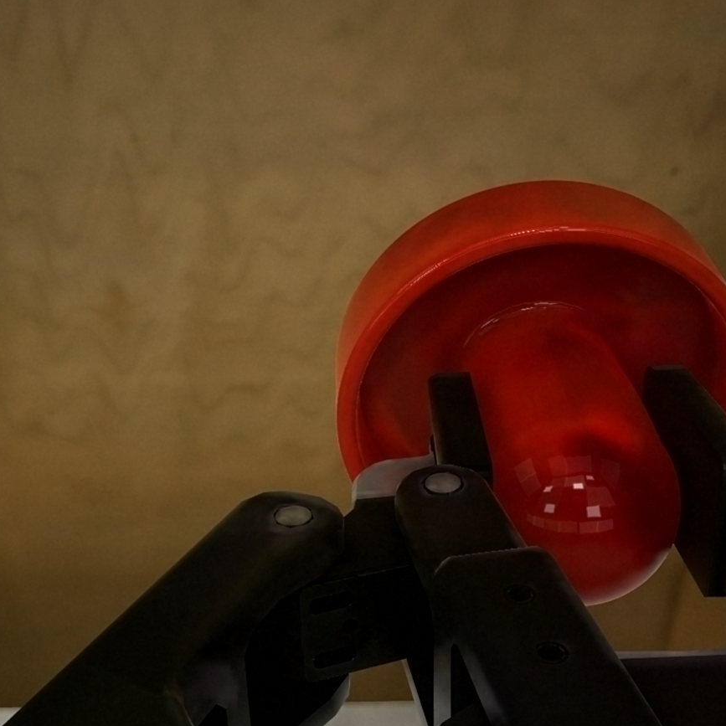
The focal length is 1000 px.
* **estimated depth of the point at (67,64):** 28.5cm
* **estimated depth of the point at (167,22):** 27.7cm
* **estimated depth of the point at (3,643):** 44.7cm
* **estimated depth of the point at (139,628):** 9.9cm
* **estimated depth of the point at (372,166):** 30.3cm
* **estimated depth of the point at (43,574):** 41.8cm
* **d(the point at (375,658), the point at (139,628)):** 3.5cm
* **lens-to-point at (375,658) distance:** 12.3cm
